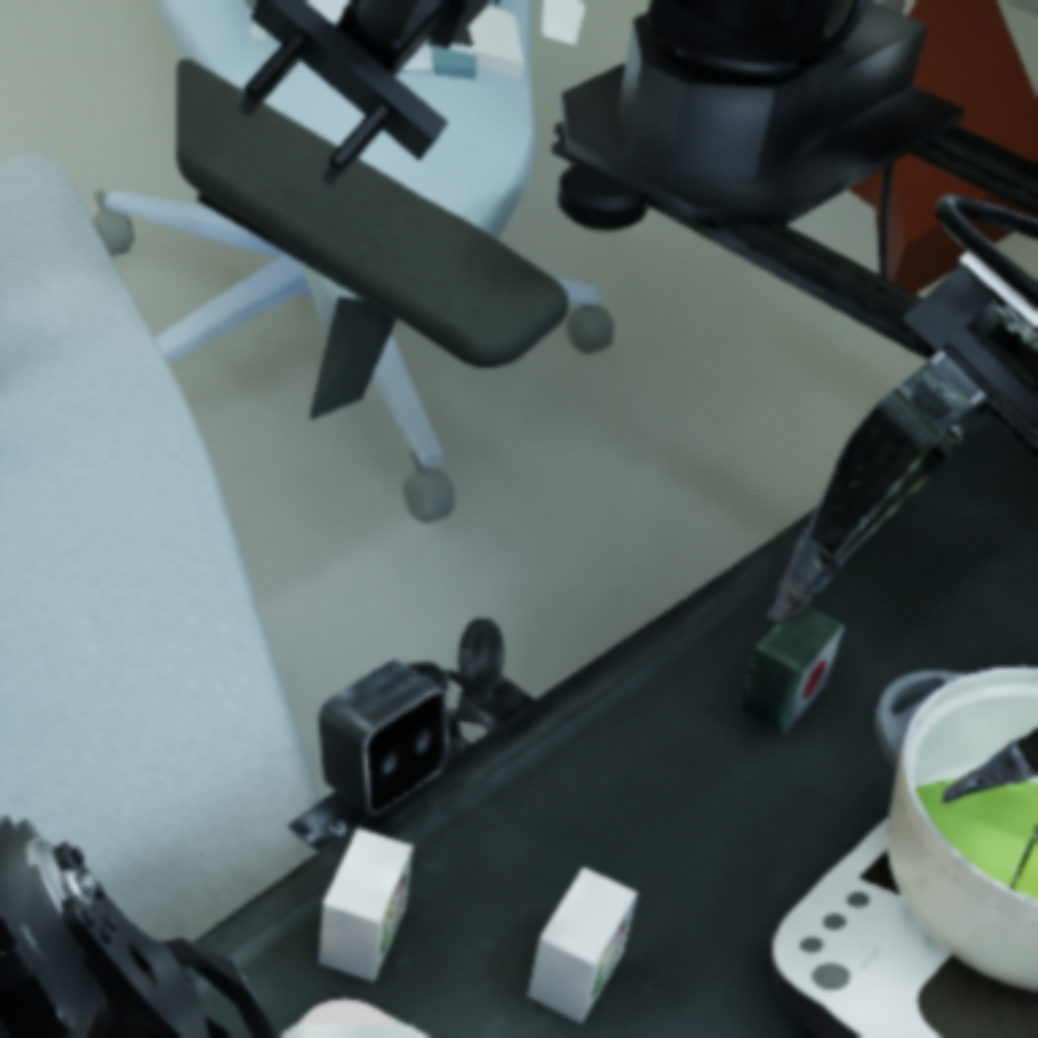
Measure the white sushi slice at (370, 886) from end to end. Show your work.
Physical span ≈ 5.0 cm
Opposite edges: (343, 969), (386, 838)
Span in the image = √((386 - 343)² + (969 - 838)²) = 138 px
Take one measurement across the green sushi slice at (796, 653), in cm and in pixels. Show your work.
Physical span ≈ 5.1 cm
Opposite edges: (763, 721), (818, 611)
Span in the image = √((818 - 763)² + (721 - 611)²) = 123 px
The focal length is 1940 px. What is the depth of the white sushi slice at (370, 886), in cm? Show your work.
Depth = focal length × physical span / span in the image = 1940 × 5.0 / 138 = 70.3 cm
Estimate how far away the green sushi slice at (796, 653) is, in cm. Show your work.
Depth = focal length × physical span / span in the image = 1940 × 5.1 / 123 = 80.4 cm
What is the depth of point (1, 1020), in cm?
33.8
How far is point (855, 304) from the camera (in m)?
1.038
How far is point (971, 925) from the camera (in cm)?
66.1
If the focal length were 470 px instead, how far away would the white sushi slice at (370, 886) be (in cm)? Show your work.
Depth = focal length × physical span / span in the image = 470 × 5.0 / 138 = 17.0 cm
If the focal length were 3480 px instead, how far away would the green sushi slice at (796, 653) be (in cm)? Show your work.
Depth = focal length × physical span / span in the image = 3480 × 5.1 / 123 = 144.3 cm
